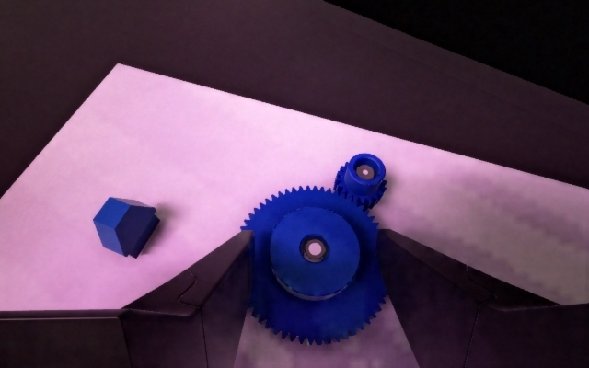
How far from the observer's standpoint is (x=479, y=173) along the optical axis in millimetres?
150

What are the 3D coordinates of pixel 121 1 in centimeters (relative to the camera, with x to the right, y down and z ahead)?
(-12.4, -13.1, 21.9)

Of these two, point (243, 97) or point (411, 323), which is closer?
point (411, 323)

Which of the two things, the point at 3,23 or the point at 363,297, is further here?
the point at 3,23

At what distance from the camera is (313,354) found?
0.112 meters

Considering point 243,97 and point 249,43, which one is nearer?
point 243,97

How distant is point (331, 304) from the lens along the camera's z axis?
0.111 metres

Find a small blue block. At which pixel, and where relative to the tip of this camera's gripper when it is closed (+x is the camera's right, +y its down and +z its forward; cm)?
[130,223], offset (-6.9, -0.7, 0.2)

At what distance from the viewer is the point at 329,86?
0.607 feet

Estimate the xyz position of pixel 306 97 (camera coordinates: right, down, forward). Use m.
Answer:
(0.007, -0.051, 0.180)

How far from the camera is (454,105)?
0.180 metres

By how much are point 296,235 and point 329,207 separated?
0.94 inches

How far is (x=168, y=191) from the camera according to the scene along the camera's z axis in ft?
0.466

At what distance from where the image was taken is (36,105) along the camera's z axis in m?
0.172

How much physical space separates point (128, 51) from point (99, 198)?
0.351 feet

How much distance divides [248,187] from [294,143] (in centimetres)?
3.4

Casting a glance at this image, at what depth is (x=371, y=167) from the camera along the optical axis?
12.9 cm

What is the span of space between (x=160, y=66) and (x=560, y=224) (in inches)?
9.00
